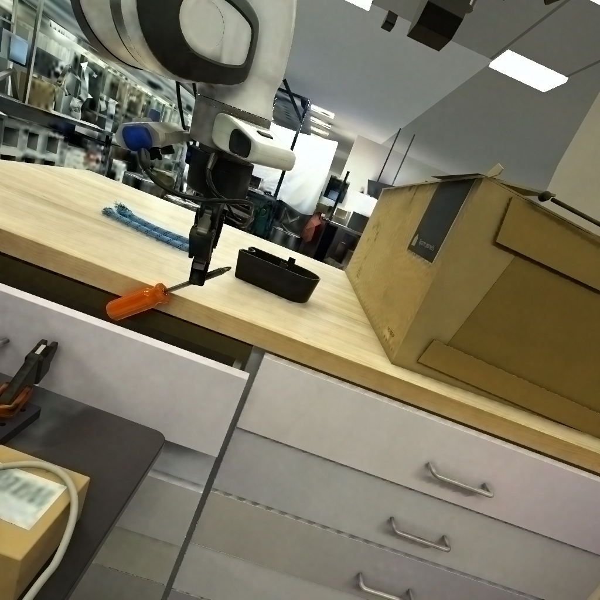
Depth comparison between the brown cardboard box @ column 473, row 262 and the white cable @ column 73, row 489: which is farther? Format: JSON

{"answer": "brown cardboard box"}

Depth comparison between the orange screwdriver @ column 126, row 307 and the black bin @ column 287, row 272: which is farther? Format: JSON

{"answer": "black bin"}

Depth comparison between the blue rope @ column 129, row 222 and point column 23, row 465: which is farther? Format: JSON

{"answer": "blue rope @ column 129, row 222"}

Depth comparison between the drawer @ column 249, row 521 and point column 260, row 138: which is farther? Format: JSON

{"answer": "drawer @ column 249, row 521"}

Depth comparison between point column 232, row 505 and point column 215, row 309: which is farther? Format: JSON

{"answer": "point column 232, row 505"}

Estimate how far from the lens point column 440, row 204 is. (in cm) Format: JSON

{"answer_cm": 64.9}

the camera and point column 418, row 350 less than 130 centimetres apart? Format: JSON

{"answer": true}

